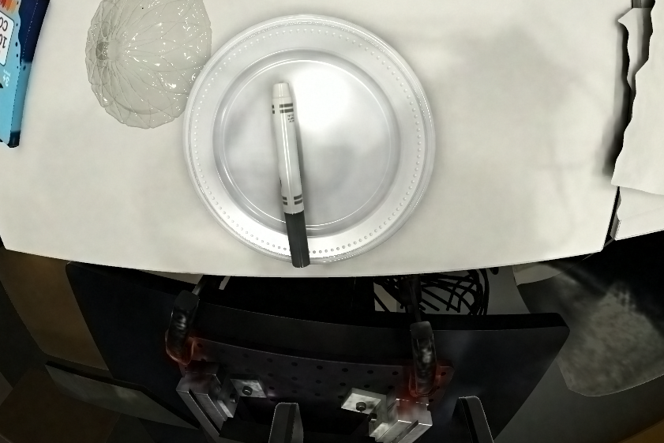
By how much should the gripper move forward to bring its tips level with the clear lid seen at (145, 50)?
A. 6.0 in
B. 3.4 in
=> A.
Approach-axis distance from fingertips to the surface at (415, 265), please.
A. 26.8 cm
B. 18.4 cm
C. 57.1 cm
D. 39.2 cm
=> B.
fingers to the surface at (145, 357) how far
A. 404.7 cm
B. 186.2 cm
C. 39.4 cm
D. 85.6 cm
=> C.
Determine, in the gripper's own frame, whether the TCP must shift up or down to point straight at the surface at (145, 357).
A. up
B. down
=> B.
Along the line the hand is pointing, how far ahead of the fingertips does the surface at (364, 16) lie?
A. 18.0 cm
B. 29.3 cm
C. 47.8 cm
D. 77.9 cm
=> A.
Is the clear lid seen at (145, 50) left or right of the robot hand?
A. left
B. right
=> A.
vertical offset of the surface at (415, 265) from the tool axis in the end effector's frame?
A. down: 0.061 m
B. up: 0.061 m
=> A.
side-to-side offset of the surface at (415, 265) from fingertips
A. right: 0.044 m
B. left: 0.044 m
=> A.
